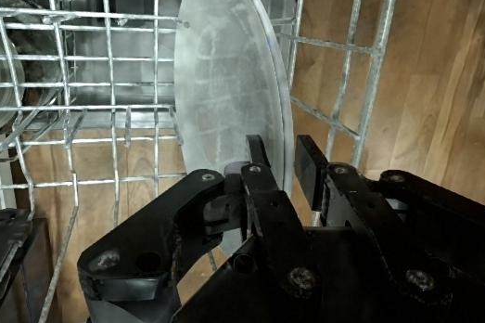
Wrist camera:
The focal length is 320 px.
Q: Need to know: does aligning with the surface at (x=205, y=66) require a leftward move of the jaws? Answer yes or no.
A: yes
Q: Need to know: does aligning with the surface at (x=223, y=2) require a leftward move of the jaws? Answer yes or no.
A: yes
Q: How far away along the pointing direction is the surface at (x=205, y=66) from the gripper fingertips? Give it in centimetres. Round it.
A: 10
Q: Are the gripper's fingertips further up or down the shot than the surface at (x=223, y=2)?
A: down
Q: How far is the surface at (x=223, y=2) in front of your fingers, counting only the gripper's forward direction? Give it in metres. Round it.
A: 0.06
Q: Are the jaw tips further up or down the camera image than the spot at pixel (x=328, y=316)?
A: up
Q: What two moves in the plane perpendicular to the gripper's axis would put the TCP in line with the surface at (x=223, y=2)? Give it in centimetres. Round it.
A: 3 to the left, 8 up
